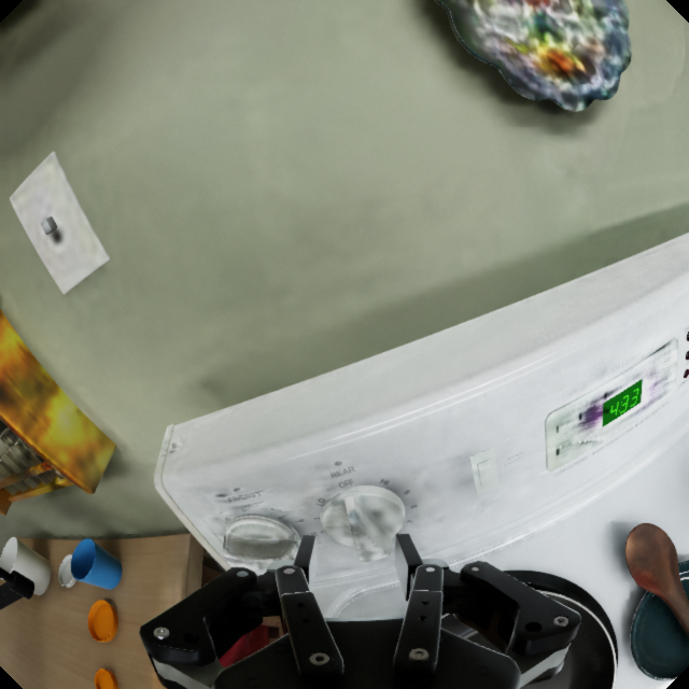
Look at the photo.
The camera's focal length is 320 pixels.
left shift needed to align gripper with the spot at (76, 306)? yes
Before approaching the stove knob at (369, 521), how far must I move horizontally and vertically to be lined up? right by 8 millimetres; up by 12 millimetres
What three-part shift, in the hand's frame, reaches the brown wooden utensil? right by 287 millimetres; down by 92 millimetres; forward by 27 millimetres
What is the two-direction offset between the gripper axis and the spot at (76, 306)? left by 254 millimetres; up by 157 millimetres
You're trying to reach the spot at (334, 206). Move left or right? left
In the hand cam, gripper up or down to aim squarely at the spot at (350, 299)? up
